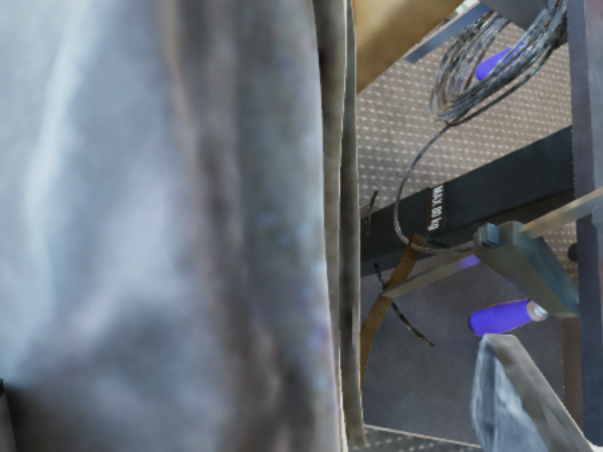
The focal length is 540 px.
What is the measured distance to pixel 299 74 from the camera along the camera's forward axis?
5.20 inches

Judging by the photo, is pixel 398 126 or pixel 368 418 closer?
pixel 368 418

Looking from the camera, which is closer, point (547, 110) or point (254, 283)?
point (254, 283)

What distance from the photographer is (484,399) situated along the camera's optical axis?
0.340ft

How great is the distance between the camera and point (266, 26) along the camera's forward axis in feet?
0.347

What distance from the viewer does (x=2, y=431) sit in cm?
9.0

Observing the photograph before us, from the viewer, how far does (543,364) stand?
40.24 inches

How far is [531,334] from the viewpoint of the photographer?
3.372ft

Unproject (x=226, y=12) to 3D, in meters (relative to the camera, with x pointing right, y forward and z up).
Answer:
(-0.013, 0.091, 0.036)

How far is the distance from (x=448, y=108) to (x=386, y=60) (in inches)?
12.41

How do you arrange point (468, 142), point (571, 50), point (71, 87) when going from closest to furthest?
point (71, 87), point (571, 50), point (468, 142)

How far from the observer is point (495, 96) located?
1463mm

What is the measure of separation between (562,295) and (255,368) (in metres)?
0.379

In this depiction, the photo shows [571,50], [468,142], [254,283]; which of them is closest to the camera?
[254,283]

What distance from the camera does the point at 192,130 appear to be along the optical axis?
0.275ft

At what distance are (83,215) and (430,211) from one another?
60.7 centimetres

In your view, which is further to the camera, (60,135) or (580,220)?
(580,220)

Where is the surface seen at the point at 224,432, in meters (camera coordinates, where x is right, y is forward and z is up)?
(-0.014, 0.097, -0.037)

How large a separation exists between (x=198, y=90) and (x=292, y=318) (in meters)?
0.055

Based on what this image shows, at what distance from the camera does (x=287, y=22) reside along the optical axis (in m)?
0.120

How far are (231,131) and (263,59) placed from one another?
0.020 metres

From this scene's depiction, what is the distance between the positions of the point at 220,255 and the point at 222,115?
0.024 m

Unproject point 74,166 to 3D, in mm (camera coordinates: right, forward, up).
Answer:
(-34, 79, 9)
